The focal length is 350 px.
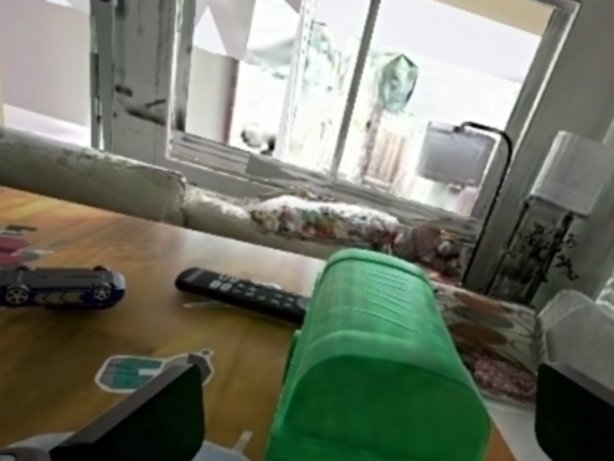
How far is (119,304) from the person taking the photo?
0.908ft

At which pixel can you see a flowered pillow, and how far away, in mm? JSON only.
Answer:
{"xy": [345, 226], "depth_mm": 1405}

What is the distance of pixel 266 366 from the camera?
0.239 m

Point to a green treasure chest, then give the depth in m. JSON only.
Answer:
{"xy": [363, 361], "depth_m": 0.107}

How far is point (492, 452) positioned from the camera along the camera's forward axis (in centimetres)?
19.5

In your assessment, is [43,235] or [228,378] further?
[43,235]

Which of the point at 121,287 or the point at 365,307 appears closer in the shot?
the point at 365,307

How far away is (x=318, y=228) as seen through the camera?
1.410 meters

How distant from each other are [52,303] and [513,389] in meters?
1.264

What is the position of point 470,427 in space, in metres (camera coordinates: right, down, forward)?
(0.056, 0.067, 0.102)

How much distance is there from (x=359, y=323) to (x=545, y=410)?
70 millimetres

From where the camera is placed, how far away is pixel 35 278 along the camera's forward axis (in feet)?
0.818

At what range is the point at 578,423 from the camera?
59mm

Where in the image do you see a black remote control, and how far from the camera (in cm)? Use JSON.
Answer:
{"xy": [271, 298], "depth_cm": 30.0}

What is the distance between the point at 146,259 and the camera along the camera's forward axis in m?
0.356

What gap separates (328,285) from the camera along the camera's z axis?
176 mm

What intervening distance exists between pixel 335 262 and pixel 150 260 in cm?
22.4

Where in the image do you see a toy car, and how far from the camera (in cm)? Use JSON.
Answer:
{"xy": [59, 294], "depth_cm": 24.4}

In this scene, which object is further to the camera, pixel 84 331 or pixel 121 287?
pixel 121 287

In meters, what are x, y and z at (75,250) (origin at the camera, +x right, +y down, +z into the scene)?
(-0.199, 0.023, 0.343)

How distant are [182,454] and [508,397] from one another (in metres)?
1.300
